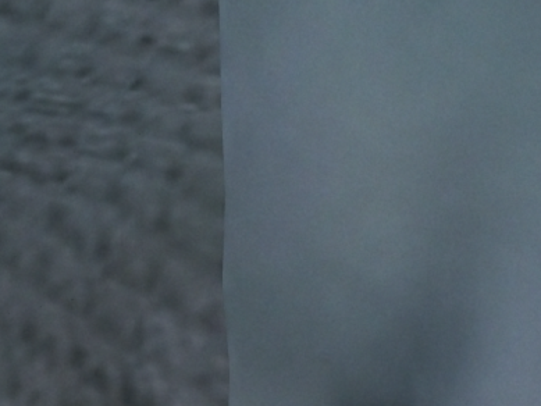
What depth does the camera see pixel x=495, y=17 at (centimeters)? Tell me briefly. Maybe 15.5 cm.
depth from camera for pixel x=67, y=38
(Unit: centimeters) Tell me briefly. Estimated at 15.4 cm.
Compute the depth of pixel x=404, y=170 in camera coordinates. (Unit: centimeters) Answer in a sentence. The camera is 15.7 cm from pixel x=404, y=170.
What depth does the camera see pixel x=199, y=196 at (centimeters)? Tell me briefly. Roughly 15.7 cm.
